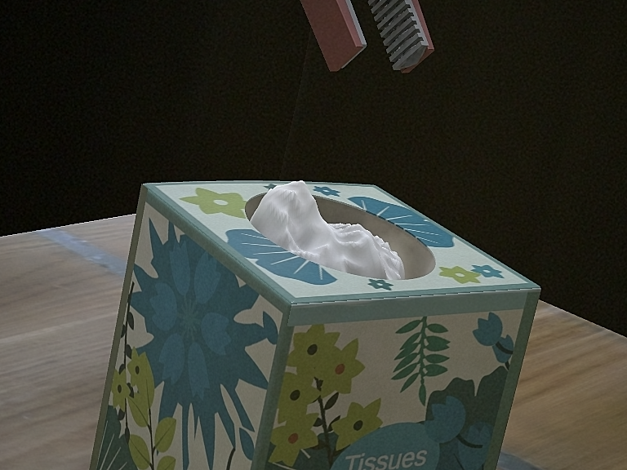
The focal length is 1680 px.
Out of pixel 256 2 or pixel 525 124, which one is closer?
pixel 525 124

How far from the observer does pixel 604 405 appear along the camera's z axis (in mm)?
874

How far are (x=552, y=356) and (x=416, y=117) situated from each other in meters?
1.584

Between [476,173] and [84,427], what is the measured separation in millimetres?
1737

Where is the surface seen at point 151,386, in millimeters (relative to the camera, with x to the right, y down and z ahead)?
(-60, 56, 625)

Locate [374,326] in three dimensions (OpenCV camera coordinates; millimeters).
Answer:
(21, 31, 573)

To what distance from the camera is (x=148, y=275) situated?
0.626 metres

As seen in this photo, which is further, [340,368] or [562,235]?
[562,235]

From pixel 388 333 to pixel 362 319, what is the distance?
14 mm

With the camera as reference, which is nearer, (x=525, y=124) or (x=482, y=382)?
(x=482, y=382)

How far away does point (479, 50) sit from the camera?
2.406 m

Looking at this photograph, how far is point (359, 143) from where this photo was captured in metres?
2.556

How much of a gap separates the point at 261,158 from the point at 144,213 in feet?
6.685

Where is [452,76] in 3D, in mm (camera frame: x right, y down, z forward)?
(203, -232, 2448)

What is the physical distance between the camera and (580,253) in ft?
7.741

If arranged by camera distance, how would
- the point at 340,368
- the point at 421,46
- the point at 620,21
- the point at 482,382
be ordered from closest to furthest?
the point at 340,368 → the point at 482,382 → the point at 421,46 → the point at 620,21

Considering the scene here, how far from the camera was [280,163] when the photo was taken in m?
2.660

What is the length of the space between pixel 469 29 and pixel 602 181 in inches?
11.83

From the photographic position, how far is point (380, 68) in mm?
2516

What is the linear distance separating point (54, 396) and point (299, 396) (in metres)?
0.221

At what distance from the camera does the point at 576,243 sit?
2.359 metres

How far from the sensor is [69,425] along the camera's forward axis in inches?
28.80

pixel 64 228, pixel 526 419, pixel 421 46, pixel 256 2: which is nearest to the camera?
pixel 421 46
